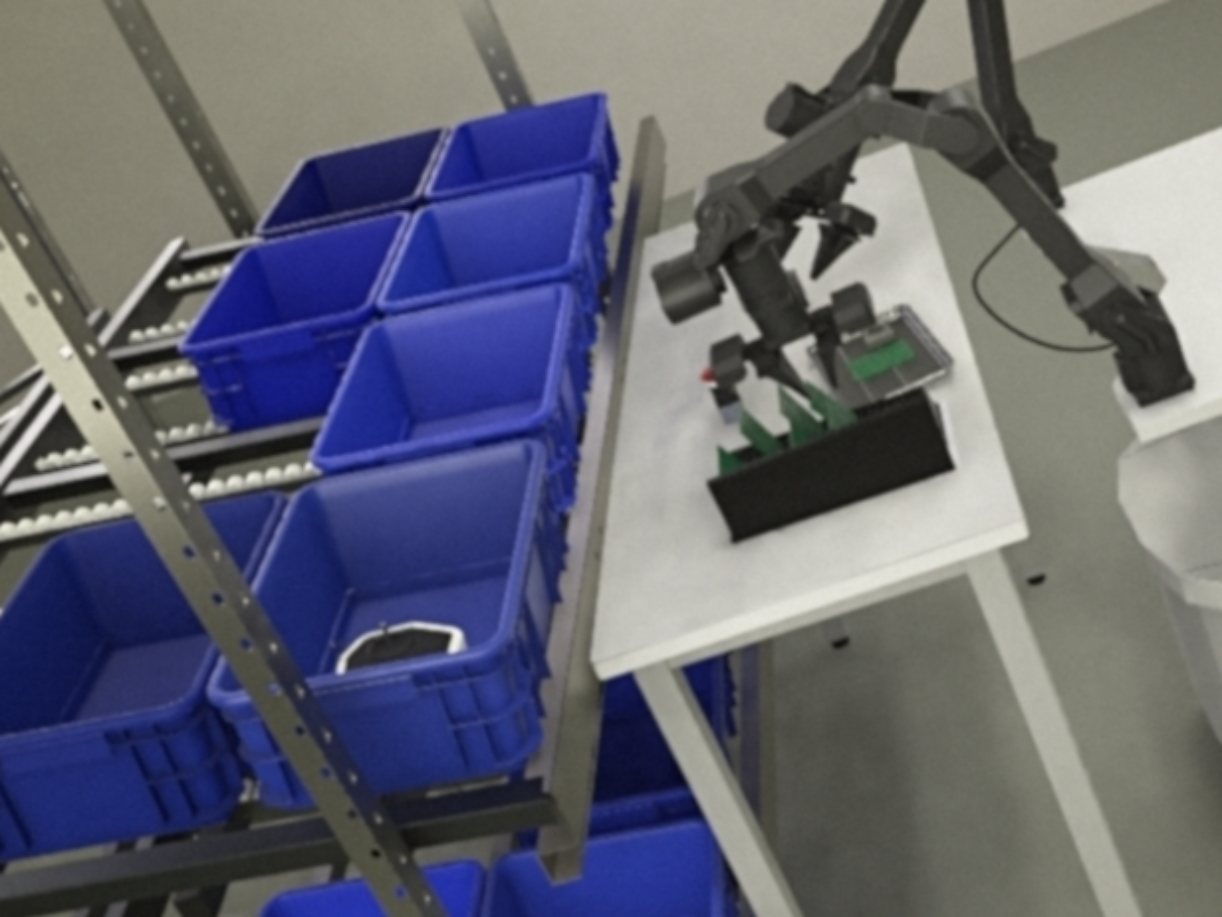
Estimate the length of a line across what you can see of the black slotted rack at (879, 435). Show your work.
Physical size ~ 29.2 cm
Edge pixels: (714, 503), (949, 424)
Apparent size = sqrt((949 - 714)**2 + (503 - 424)**2) = 248 px
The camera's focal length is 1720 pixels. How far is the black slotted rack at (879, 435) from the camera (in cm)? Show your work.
Distance from the camera = focal length * physical size / apparent size = 1720 * 29.2 / 248 = 202.5 cm
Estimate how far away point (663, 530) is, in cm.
202.5
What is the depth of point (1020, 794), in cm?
267.5
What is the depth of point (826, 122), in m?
1.73
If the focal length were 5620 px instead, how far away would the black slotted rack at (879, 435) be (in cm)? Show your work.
Distance from the camera = focal length * physical size / apparent size = 5620 * 29.2 / 248 = 661.7 cm
